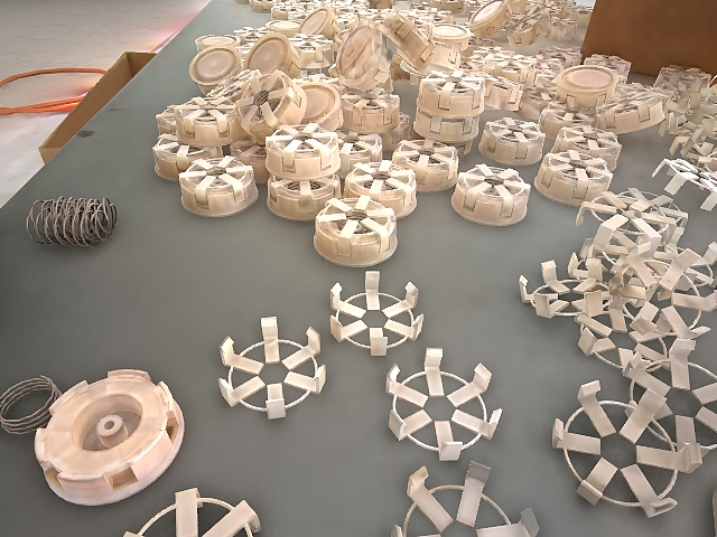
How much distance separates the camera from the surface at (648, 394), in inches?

Estimated at 9.5 inches.

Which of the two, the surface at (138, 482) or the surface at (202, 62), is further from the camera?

The surface at (202, 62) is deeper.

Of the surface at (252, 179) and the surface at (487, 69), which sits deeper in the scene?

The surface at (487, 69) is more distant.

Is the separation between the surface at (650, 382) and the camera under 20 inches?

yes

